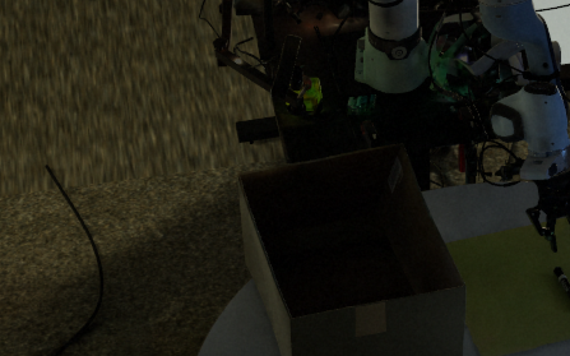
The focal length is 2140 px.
Which object has the greater depth, the surface at 88,203 or the cardboard box at 328,262?
the surface at 88,203

Which object has the greater depth, the surface at 454,83 or the surface at 430,326?
the surface at 454,83

Which object has the greater depth, the surface at 552,257 or the surface at 63,226?
the surface at 63,226

Tell me how far it is between the surface at 552,257 and the cardboard box at 328,262. I need it in centimetres.
about 48 centimeters

Guess how far the surface at 416,193 is from the lens. I need it in centimetres.
about 439 centimeters

Find the distance between the surface at 454,83 and the surface at 430,326. I need it in centimetres.
about 87 centimeters

Need depth of the surface at 372,87 from the camera. I need it in centimetres.
about 485 centimeters

